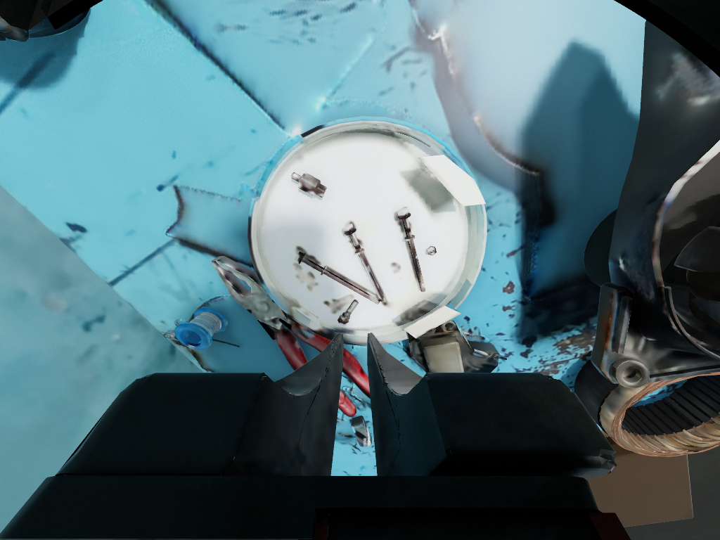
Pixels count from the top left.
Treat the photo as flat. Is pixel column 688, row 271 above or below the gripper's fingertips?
above
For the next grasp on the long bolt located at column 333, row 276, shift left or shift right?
left
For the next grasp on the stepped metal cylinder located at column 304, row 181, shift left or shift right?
left
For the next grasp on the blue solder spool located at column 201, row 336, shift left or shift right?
left
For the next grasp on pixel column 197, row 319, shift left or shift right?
left
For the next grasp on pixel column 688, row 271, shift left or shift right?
right
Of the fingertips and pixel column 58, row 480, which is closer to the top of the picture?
the fingertips
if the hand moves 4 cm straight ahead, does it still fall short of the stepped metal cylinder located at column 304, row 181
yes
